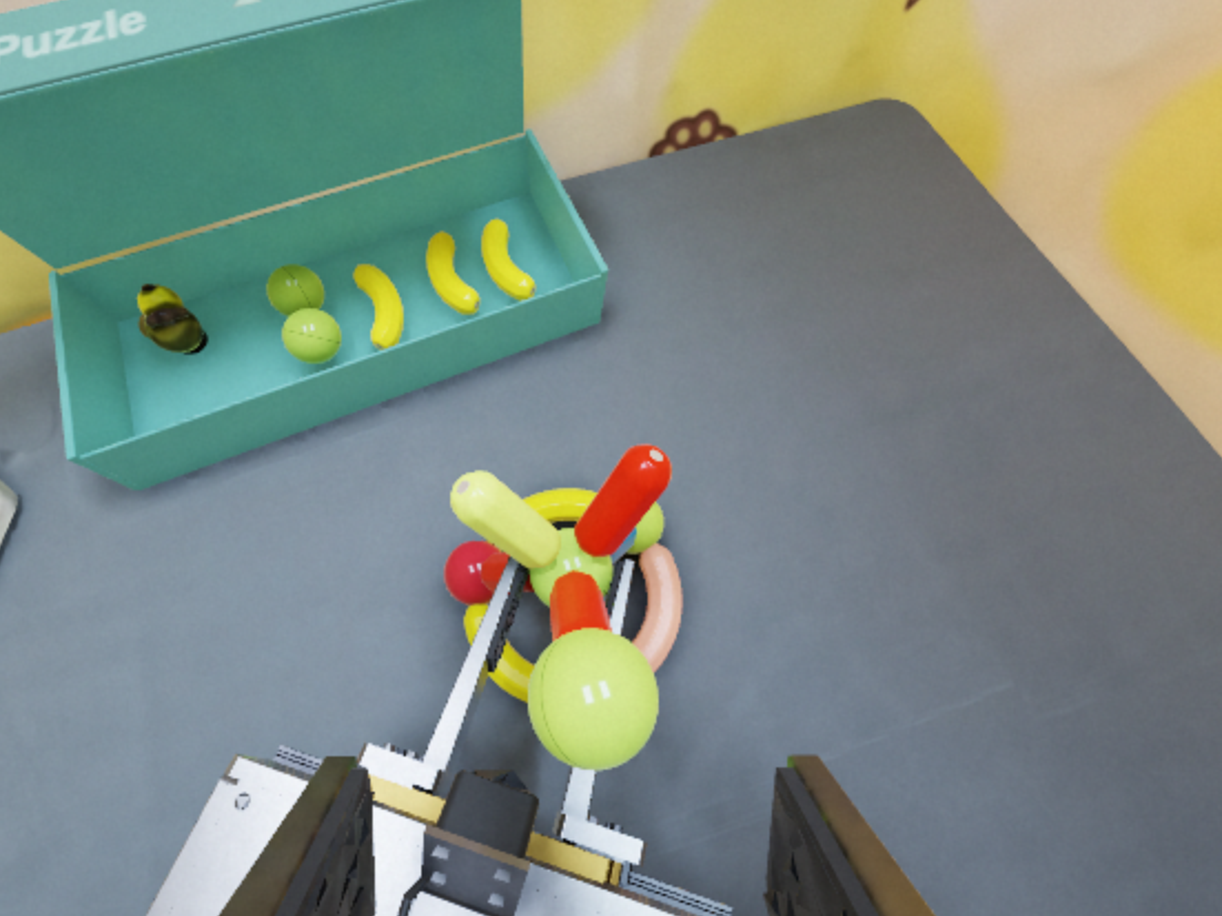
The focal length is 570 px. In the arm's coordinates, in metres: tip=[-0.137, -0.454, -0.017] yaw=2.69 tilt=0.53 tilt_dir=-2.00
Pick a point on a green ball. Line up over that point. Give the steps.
Green ball: at (593, 701)
Spot straight below the gripper: (570, 765)
Gap right in the image ≈ 0.005 m
Gap up in the image ≈ 0.015 m
Image right, in the arm's axes = (cos(yaw), sin(yaw)) = (cos(2.69), sin(2.69)) = (-0.900, 0.436)
Image up, in the arm's axes = (-sin(yaw), cos(yaw)) = (-0.436, -0.900)
Move = gap right × image right + gap up × image up = 0.005 × (-0.900, 0.436) + 0.015 × (-0.436, -0.900) = (-0.011, -0.011) m
Goal = tip + move = (-0.137, -0.454) + (-0.011, -0.011) = (-0.148, -0.465) m
Length of the move = √((-0.011)² + (-0.011)²) = 0.016 m
Lined up to begin with (within 0.02 m)? 0.016 < 0.02, so yes
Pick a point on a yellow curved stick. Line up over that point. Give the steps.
Yellow curved stick: at (438, 251)
Spot straight below the gripper: (570, 765)
Gap right in the image ≈ -0.086 m
Gap up in the image ≈ 0.286 m
Image right, in the arm's axes = (cos(yaw), sin(yaw)) = (cos(2.69), sin(2.69)) = (-0.900, 0.436)
Image up, in the arm's axes = (-sin(yaw), cos(yaw)) = (-0.436, -0.900)
Move = gap right × image right + gap up × image up = -0.086 × (-0.900, 0.436) + 0.286 × (-0.436, -0.900) = (-0.047, -0.295) m
Goal = tip + move = (-0.137, -0.454) + (-0.047, -0.295) = (-0.184, -0.749) m
Length of the move = √((-0.047)² + (-0.295)²) = 0.299 m
Lined up to begin with (within 0.02 m)? 0.299 ≥ 0.02, so no
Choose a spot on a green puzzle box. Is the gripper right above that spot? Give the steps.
Green puzzle box: at (174, 74)
Spot straight below the gripper: (570, 765)
Gap right in the image ≈ -0.181 m
Gap up in the image ≈ 0.280 m
Image right, in the arm's axes = (cos(yaw), sin(yaw)) = (cos(2.69), sin(2.69)) = (-0.900, 0.436)
Image up, in the arm's axes = (-sin(yaw), cos(yaw)) = (-0.436, -0.900)
Move = gap right × image right + gap up × image up = -0.181 × (-0.900, 0.436) + 0.280 × (-0.436, -0.900) = (0.041, -0.331) m
Goal = tip + move = (-0.137, -0.454) + (0.041, -0.331) = (-0.096, -0.785) m
Length of the move = √(0.041² + (-0.331)²) = 0.334 m
Lined up (within 0.02 m)? 0.334 ≥ 0.02, so no
